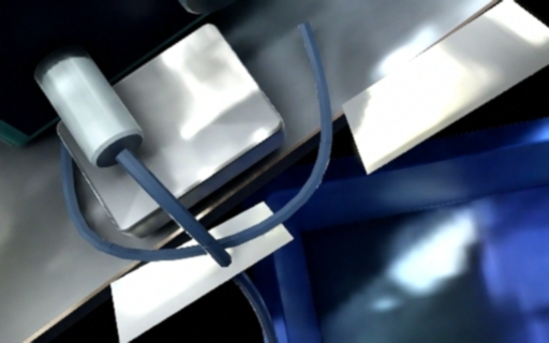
Depth-wise, the spot at (280, 274) exceeds the spot at (103, 152) by 9in.
Relative to the camera, the spot at (121, 180) sits at a depth of 7in.
When the spot at (197, 270) and the spot at (164, 341) are compared by camera distance, the farther is the spot at (164, 341).
The distance between the camera and the spot at (330, 36) comes out to 8in.
